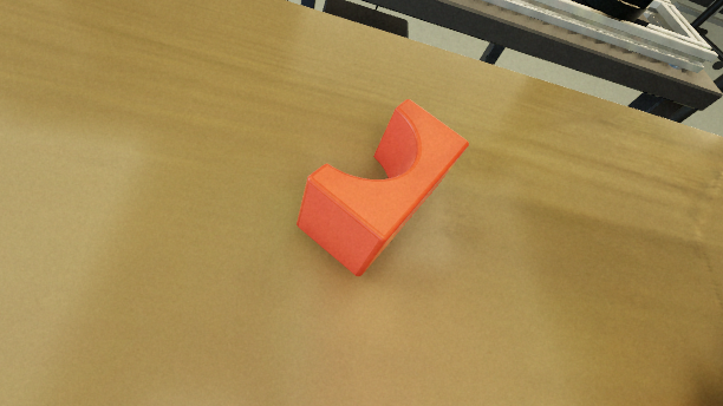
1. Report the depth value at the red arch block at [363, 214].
Roughly 101 millimetres.
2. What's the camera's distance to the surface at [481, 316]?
Roughly 127 millimetres.
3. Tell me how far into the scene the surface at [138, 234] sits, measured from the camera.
Roughly 111 millimetres.
